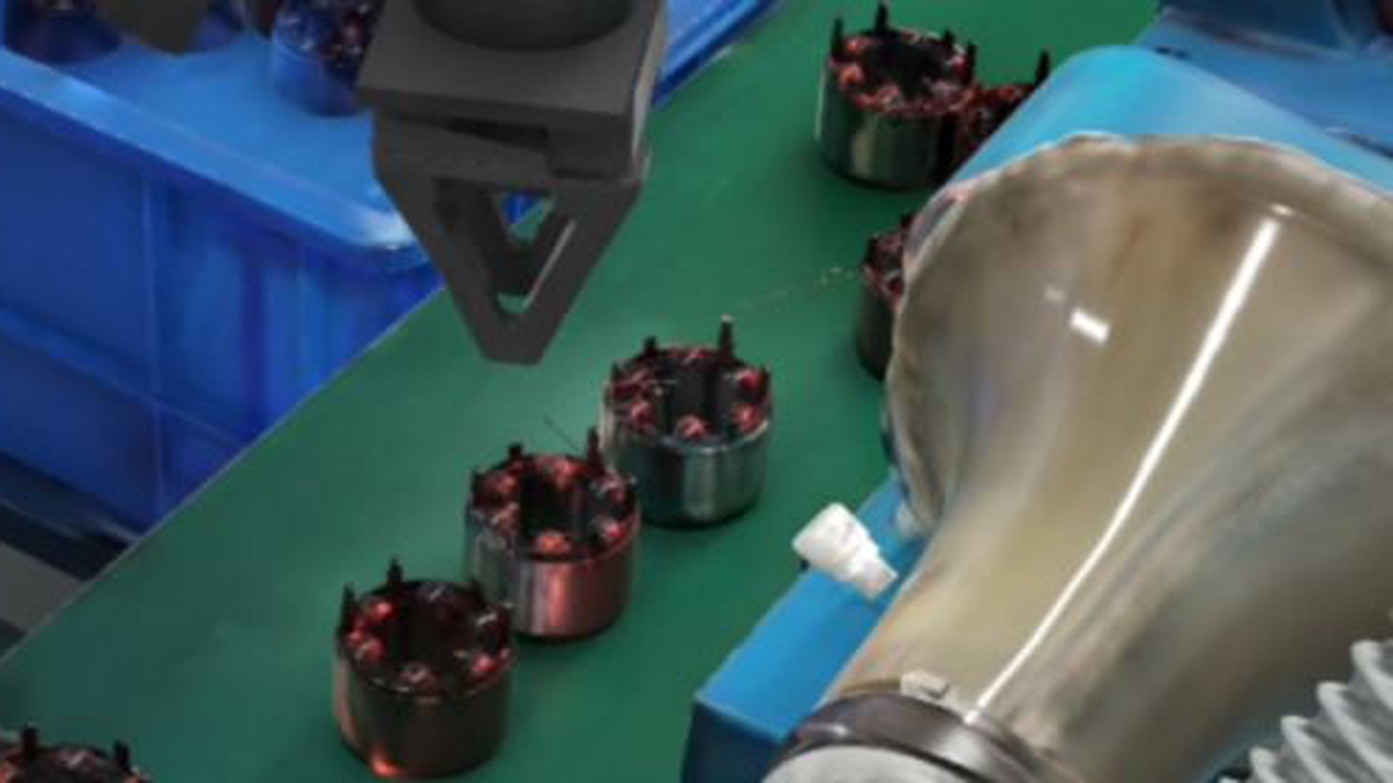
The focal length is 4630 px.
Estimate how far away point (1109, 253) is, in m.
1.092
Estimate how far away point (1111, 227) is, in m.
1.094
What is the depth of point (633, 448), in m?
1.322
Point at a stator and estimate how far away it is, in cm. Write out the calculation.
Pixel: (549, 527)
Edge pixels: (461, 525), (637, 538)
Size in the image = sqrt((637 - 461)**2 + (538 - 525)**2) = 176 px
Actual size ~ 4.9 cm
Distance = focal length * actual size / size in the image = 4630 * 4.9 / 176 = 128.9 cm
